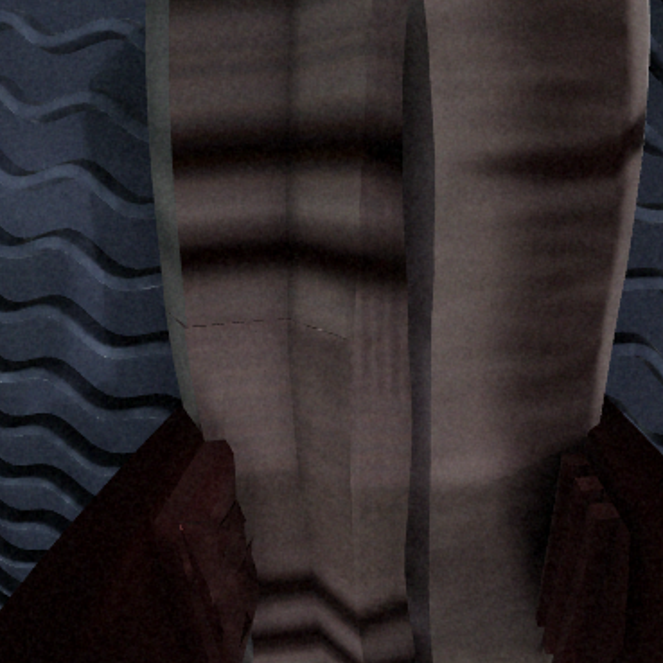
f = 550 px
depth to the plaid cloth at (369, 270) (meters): 0.04
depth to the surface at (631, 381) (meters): 0.09
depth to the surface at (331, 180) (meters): 0.04
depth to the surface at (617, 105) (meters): 0.03
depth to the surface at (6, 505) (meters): 0.11
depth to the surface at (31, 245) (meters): 0.09
